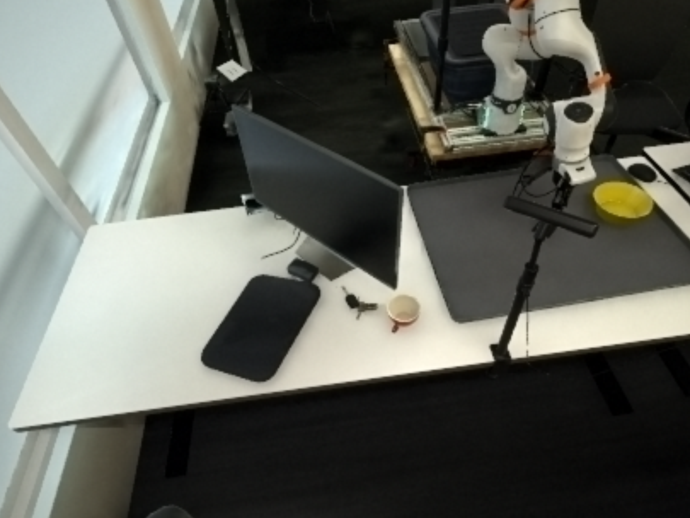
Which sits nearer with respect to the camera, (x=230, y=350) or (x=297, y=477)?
(x=230, y=350)

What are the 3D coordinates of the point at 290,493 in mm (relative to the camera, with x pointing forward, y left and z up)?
(1664, 207, -898)

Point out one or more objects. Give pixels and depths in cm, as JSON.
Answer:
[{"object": "monitor", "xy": [355, 224], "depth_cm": 116.1}, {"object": "cup", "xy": [401, 310], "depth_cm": 127.5}, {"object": "laptop sleeve", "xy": [266, 326], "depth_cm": 126.8}, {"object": "yellow bowl", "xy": [609, 196], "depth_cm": 150.0}]

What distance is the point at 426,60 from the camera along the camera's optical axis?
7.571 ft

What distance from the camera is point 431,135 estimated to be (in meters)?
1.881

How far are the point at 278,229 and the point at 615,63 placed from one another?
7.203 feet

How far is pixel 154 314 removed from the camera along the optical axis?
1.356 metres

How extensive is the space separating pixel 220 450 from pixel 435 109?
1.702m

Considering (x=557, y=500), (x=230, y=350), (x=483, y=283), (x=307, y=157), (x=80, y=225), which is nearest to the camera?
(x=307, y=157)

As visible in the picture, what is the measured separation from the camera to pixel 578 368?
189.0 centimetres

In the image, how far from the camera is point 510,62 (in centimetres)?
157.3

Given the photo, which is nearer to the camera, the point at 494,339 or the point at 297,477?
the point at 494,339

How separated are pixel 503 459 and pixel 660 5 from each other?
2353 mm

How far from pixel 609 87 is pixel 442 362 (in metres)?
0.855

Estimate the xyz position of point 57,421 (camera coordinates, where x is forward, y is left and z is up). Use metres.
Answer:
(1.151, 0.753, -0.427)

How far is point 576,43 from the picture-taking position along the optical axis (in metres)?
1.135

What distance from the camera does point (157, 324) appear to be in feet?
4.361

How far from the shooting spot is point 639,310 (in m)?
1.218
